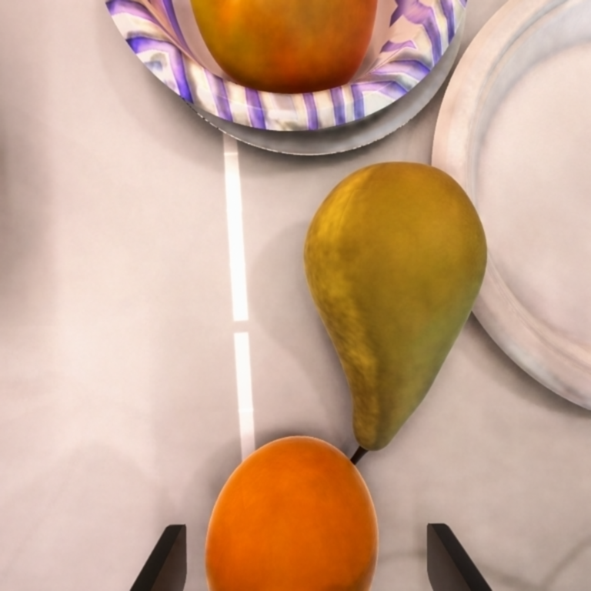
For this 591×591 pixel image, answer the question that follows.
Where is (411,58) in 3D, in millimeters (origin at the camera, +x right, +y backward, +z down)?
(45, -113, -92)

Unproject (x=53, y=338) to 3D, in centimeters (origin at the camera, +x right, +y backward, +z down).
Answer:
(-11.6, -13.8, 2.0)

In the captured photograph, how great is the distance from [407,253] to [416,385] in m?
0.053

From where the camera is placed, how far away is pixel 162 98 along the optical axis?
0.470 ft

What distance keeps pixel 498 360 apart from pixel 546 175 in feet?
0.320

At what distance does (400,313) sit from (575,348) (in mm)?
118

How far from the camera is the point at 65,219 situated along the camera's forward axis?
0.459ft

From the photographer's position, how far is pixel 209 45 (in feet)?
0.358

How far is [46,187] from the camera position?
14.0 centimetres

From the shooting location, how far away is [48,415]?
137mm

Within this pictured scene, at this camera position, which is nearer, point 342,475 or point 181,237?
point 342,475

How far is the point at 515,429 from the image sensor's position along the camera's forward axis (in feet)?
0.476

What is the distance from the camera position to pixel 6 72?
5.54 inches

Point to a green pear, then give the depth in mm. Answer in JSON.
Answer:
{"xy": [387, 255], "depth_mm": 80}

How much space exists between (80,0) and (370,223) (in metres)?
0.189

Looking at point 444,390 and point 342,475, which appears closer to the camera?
point 342,475

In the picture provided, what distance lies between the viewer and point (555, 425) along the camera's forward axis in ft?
0.479
